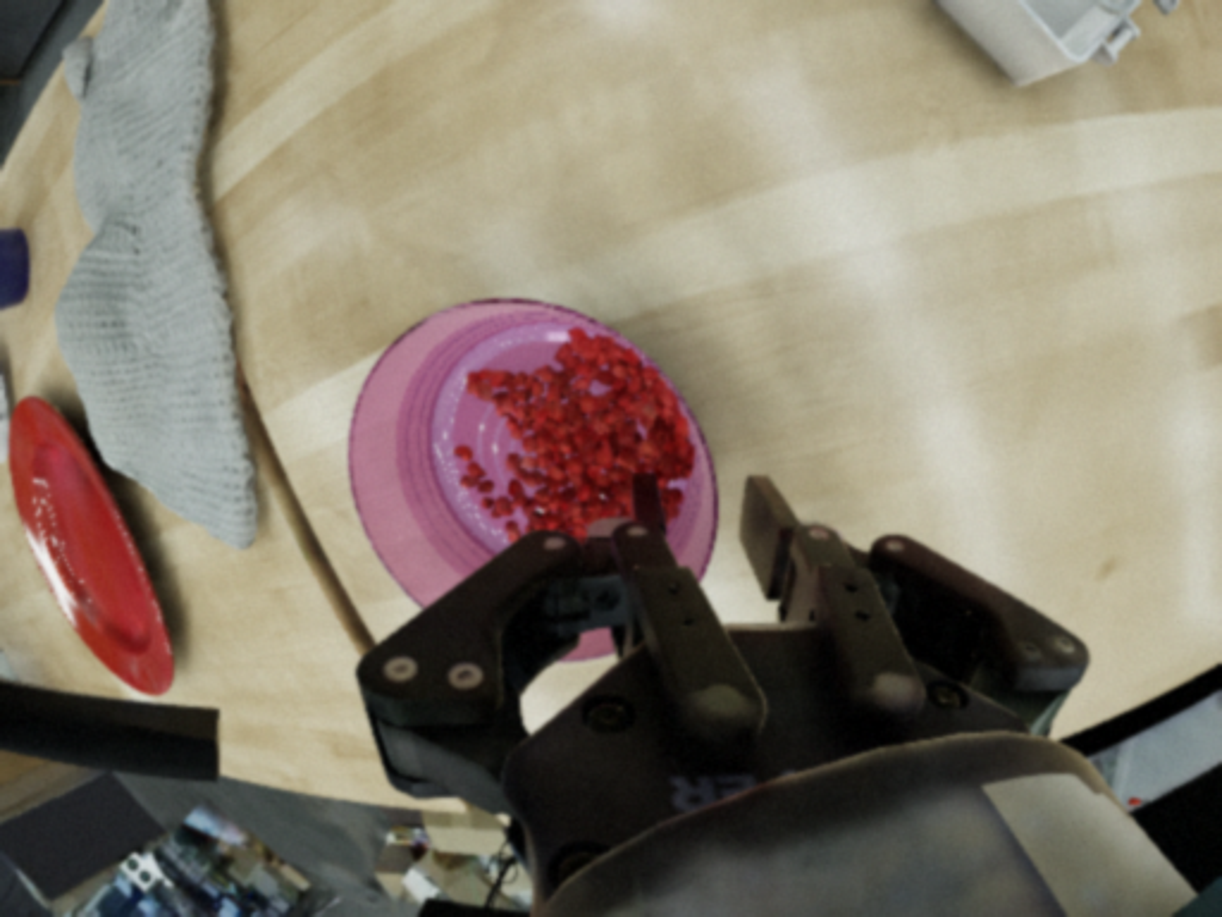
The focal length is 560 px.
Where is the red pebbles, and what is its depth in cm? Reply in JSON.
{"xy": [605, 345], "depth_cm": 17.5}
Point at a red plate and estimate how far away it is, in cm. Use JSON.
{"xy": [77, 559], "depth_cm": 33.3}
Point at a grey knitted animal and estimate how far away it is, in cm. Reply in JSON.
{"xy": [151, 79], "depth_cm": 16.8}
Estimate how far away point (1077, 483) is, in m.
0.167
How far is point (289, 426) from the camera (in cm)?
23.0
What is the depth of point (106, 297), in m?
0.200
